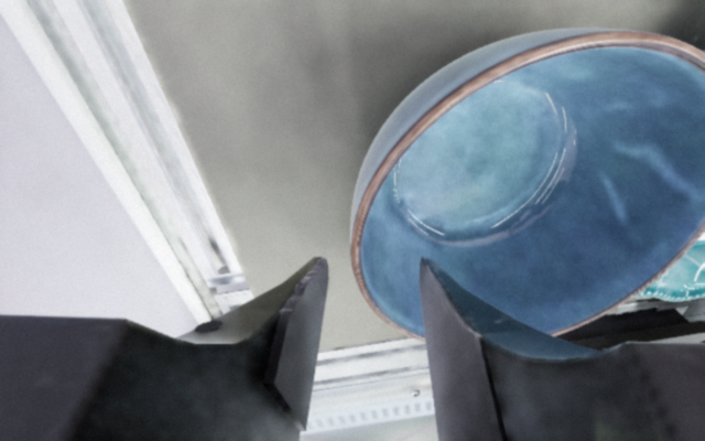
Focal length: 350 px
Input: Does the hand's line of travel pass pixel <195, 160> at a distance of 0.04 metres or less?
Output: no
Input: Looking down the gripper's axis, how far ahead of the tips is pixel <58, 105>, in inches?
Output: roughly 3.1 inches
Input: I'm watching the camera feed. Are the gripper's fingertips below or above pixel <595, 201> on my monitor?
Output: below
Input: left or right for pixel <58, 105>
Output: left
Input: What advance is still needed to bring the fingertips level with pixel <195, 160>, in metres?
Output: roughly 0.051 metres
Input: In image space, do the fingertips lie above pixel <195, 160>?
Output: no
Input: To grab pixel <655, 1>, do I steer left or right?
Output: right
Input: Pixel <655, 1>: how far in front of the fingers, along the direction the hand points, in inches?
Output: roughly 3.7 inches
